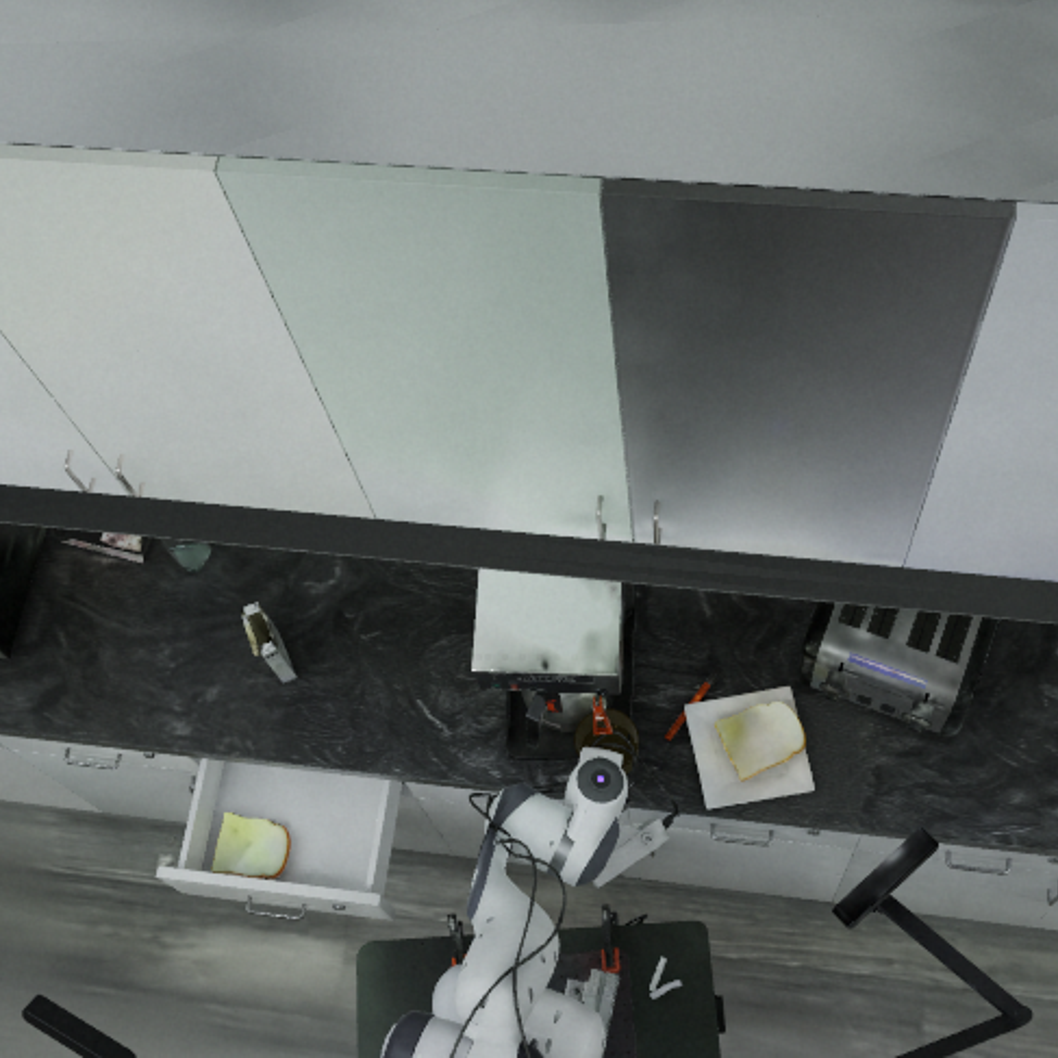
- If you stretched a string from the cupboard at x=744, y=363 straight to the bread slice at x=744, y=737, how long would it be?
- 1.05 m.
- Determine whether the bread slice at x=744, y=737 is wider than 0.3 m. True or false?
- False.
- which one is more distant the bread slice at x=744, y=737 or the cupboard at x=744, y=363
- The bread slice.
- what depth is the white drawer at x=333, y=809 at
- 2.99 m.
